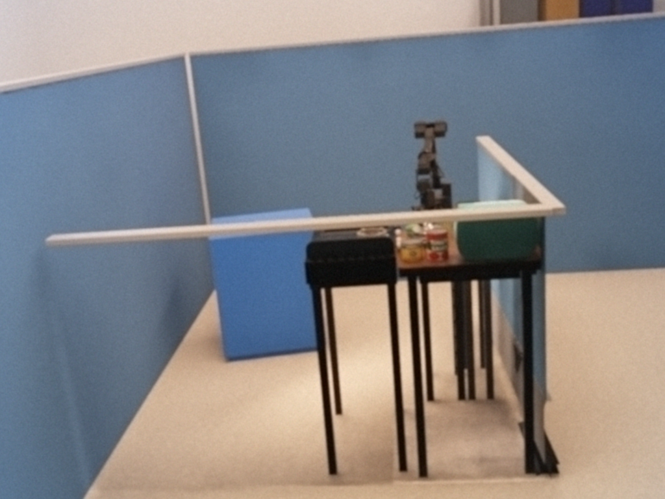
Where along the depth axis is the tomato sauce can at (441, 247), counting from the camera?
A) 4.62 m
B) 2.28 m
B)

the depth at the pineapple can at (411, 254)?
A) 3.97 m
B) 6.86 m
C) 2.30 m
C)

Pixel (103, 427) is how far from the camera?
A) 1.39 m
B) 2.71 m
B)

Distance between the tomato sauce can at (441, 247) and the pineapple can at (411, 254) please
A) 0.16 m
B) 0.05 m
C) 0.03 m
D) 0.09 m
D)

Range to pixel (489, 484)?
A) 7.22 m
B) 4.17 m
C) 2.41 m
C)

What's the camera depth reading for pixel (604, 122)?
A) 3.98 m
B) 7.02 m
C) 2.26 m
D) 12.39 m
A)

how about pixel (524, 405), is it farther than 1 m from the camera
A) No
B) Yes
B)

